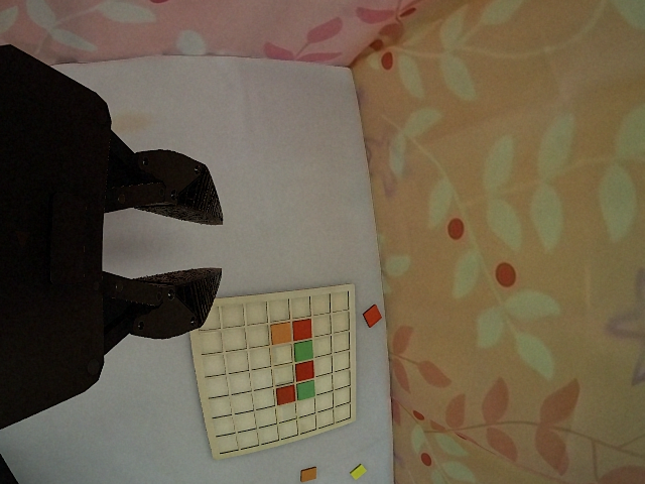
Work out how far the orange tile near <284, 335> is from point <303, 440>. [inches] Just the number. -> 6.8
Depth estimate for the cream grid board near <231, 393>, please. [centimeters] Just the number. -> 33.7
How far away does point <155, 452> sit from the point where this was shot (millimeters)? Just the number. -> 287
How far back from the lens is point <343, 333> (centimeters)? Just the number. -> 41.2
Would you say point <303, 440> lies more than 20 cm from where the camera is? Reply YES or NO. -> YES
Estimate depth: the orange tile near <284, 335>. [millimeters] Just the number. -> 369
